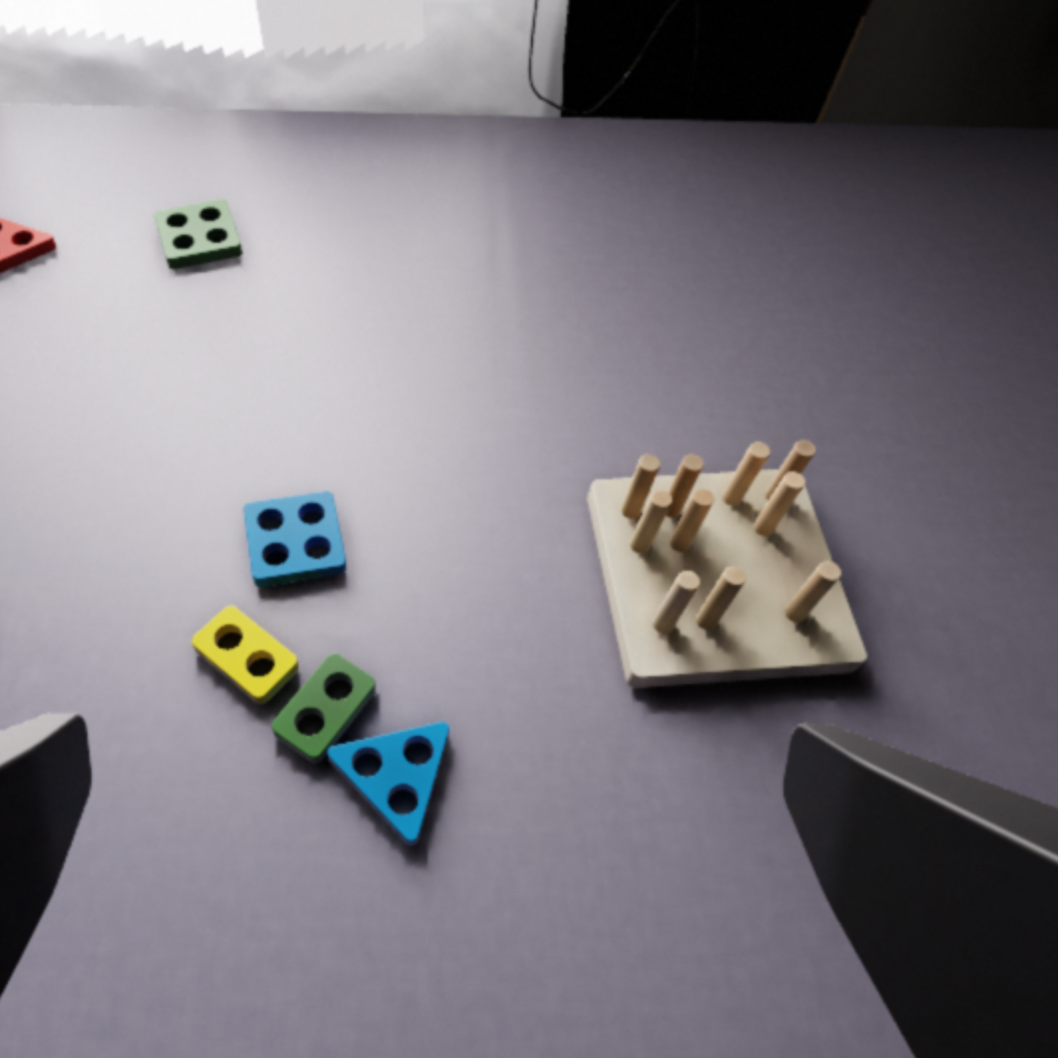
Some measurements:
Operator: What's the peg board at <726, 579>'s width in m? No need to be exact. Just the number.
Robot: 0.11
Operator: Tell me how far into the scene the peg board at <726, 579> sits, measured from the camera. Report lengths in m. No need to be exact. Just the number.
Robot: 0.36
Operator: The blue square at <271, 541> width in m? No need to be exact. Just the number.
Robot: 0.04
